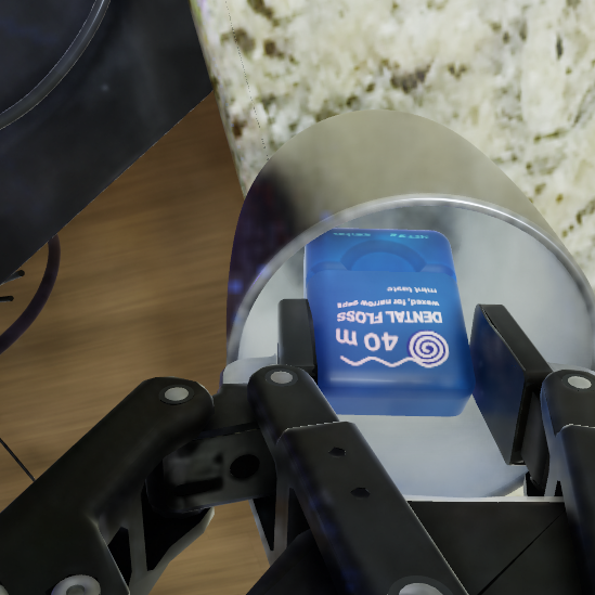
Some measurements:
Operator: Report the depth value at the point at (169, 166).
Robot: Approx. 1077 mm.
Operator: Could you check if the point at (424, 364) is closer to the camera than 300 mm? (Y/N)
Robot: Y.
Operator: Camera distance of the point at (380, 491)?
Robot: Approx. 89 mm.
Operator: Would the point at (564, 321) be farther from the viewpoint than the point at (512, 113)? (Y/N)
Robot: N.
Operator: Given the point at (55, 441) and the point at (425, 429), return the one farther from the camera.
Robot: The point at (55, 441).
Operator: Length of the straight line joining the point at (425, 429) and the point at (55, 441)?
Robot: Approx. 1211 mm.
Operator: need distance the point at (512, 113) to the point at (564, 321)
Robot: Approx. 96 mm.
